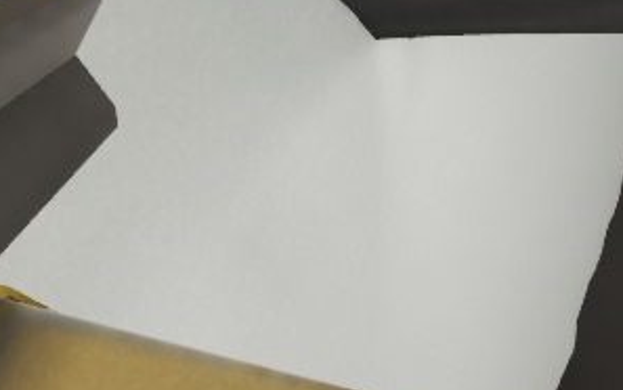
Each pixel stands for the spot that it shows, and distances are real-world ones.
straight-line distance pixel (296,1) to pixel (34,53): 199 cm
pixel (584,24) distance from viewpoint: 184 cm
pixel (191,13) camera depth: 181 cm
spatial distance pixel (584,24) to pixel (426,15): 40 cm
pixel (210,97) z-depth: 186 cm
pixel (426,15) distance to camera: 206 cm
pixel (208,82) depth from viewpoint: 185 cm
